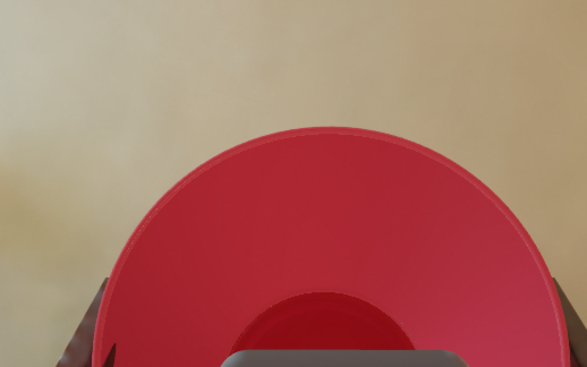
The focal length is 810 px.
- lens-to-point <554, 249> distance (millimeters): 246
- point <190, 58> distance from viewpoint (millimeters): 321
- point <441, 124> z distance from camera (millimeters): 270
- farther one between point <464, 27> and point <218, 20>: point <218, 20>
